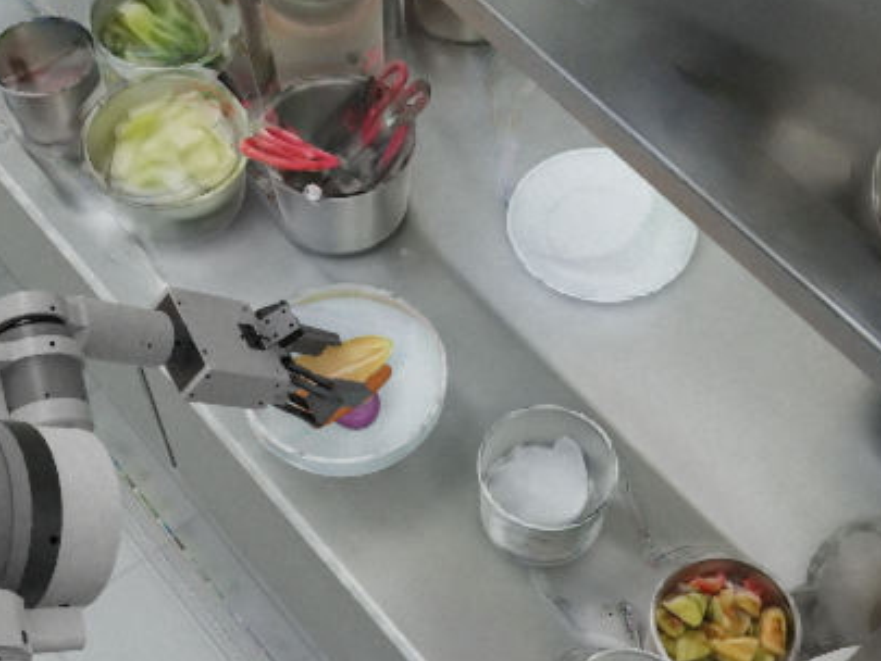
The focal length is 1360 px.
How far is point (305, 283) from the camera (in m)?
1.391
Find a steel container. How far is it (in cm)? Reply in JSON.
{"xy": [42, 96], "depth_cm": 137.6}
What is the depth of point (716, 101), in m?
0.890
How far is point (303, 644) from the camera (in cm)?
209.6
